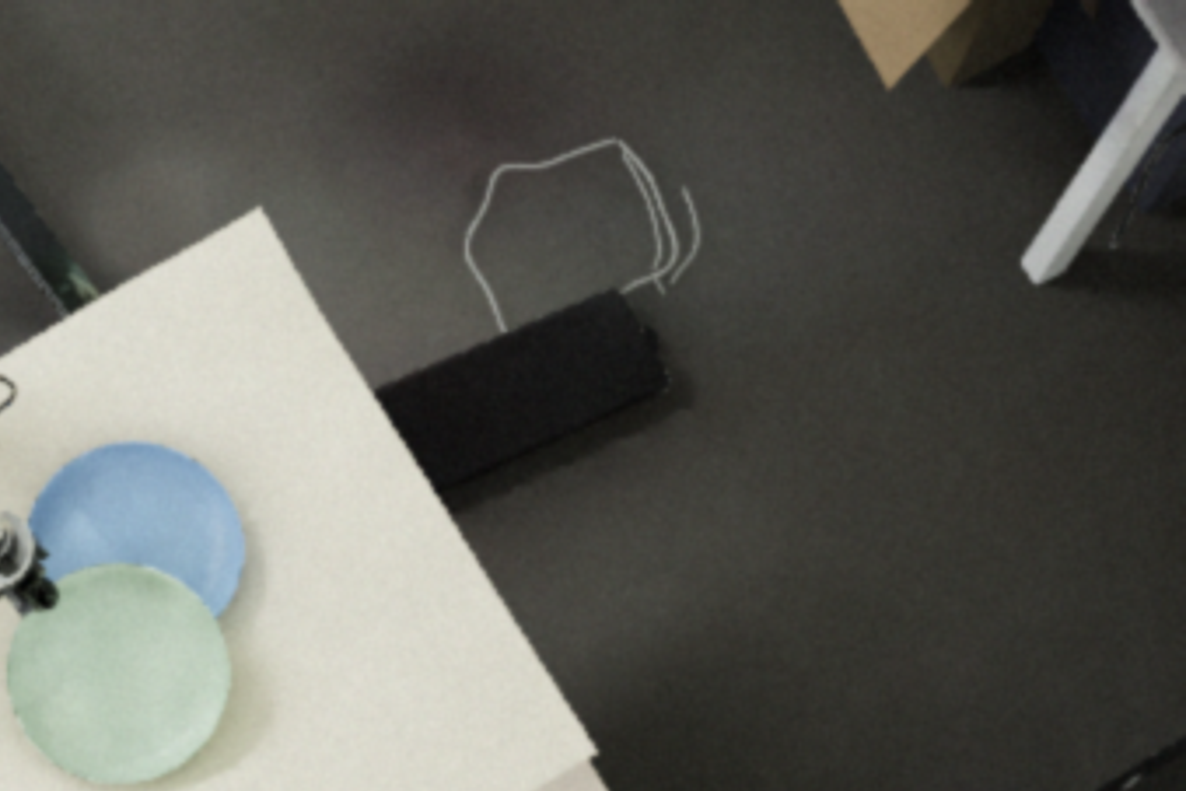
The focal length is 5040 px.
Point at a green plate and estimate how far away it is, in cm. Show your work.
Pixel: (106, 663)
Endpoints: (7, 673), (230, 673)
Apparent size = 230 − 7 = 223 px
True size ≈ 19.1 cm
Distance = focal length × true size / apparent size = 5040 × 19.1 / 223 = 431.7 cm
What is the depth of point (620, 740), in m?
5.186
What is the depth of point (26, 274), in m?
5.280
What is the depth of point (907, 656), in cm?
523.0
